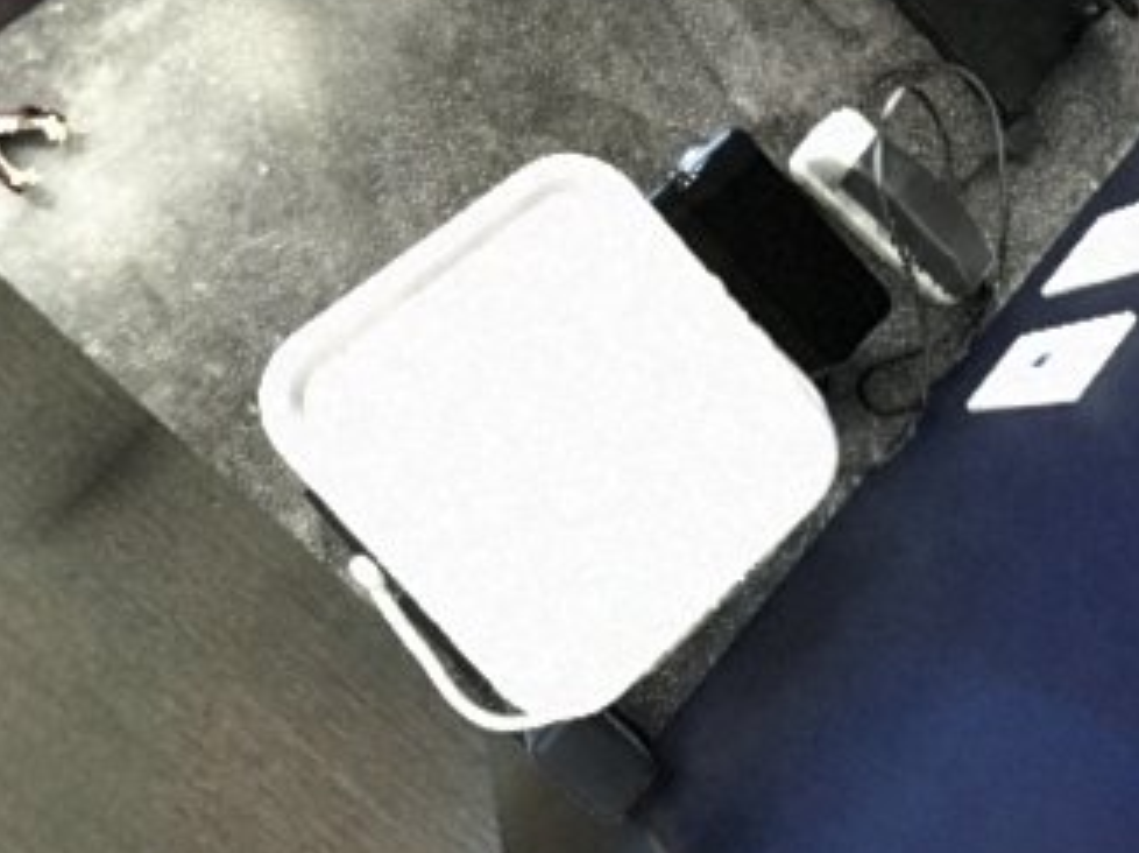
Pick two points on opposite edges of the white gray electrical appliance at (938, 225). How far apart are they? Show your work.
Real size ≈ 11.4 cm
Endpoints: (911, 154), (966, 296)
Apparent size = sqrt((966 - 911)^2 + (296 - 154)^2) = 152 px
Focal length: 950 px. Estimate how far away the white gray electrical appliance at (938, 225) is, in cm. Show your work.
Distance from the camera = focal length * real size / apparent size = 950 * 11.4 / 152 = 71.2 cm
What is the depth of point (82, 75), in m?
0.60
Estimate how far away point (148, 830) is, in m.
1.28
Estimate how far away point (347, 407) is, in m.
0.39
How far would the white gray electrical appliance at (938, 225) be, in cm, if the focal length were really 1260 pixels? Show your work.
Distance from the camera = focal length * real size / apparent size = 1260 * 11.4 / 152 = 94.5 cm
